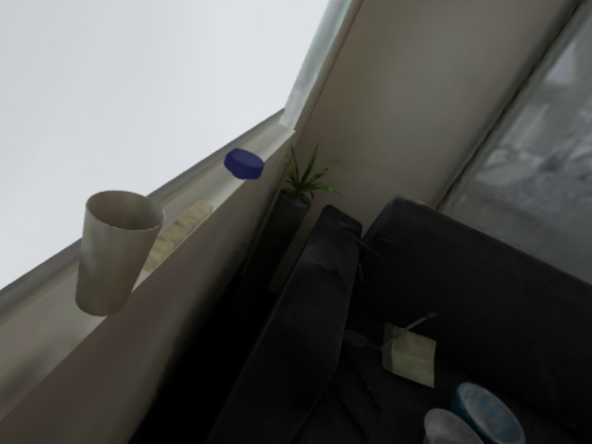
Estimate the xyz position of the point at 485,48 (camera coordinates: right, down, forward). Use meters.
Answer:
(0.618, -0.584, 1.333)

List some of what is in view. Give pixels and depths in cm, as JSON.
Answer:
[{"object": "pale yellow square slab", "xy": [398, 356], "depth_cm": 111.2}, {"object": "potted plant", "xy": [261, 264], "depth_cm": 147.6}, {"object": "dark blue cylinder", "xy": [249, 165], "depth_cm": 70.8}, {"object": "beige rectangular slab", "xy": [198, 212], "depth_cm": 55.2}, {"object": "cup", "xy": [109, 264], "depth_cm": 32.0}, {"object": "bowl", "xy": [442, 420], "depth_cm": 98.6}]

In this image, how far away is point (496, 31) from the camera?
1.309m

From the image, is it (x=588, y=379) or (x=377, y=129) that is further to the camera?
(x=377, y=129)

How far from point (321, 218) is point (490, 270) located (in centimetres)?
49.3

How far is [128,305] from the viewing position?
42.3 cm

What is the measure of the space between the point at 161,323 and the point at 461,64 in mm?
1285

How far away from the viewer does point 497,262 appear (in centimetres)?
116.8

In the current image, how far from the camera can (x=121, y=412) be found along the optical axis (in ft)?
2.262

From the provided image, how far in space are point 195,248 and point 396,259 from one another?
2.400 ft

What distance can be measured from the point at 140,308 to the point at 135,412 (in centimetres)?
51.0

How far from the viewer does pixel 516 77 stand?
1.356 m

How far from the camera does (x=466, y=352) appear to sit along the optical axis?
1259mm

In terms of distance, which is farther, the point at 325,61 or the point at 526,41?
the point at 526,41

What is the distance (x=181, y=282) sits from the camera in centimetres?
64.8

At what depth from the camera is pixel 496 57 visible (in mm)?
1340

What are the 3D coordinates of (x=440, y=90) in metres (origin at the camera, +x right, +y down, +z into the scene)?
(0.497, -0.471, 1.409)

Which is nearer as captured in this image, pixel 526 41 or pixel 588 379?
pixel 588 379
